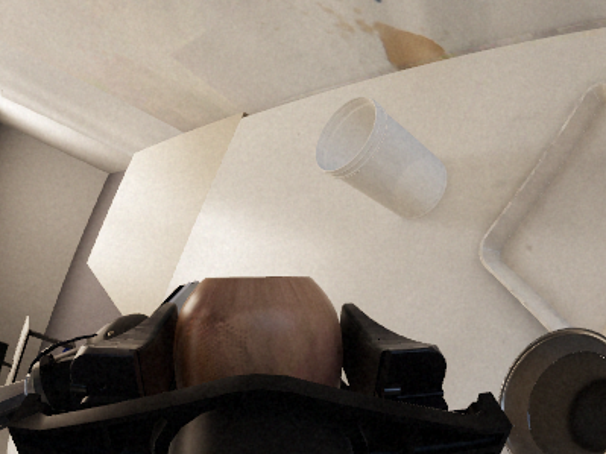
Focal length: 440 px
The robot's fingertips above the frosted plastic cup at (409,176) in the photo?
No.
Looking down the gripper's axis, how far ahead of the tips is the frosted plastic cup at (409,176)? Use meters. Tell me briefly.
0.286 meters in the pointing direction.
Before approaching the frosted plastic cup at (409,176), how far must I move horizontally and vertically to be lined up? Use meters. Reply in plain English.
0.169 meters right and 0.015 meters up in the end effector's frame.
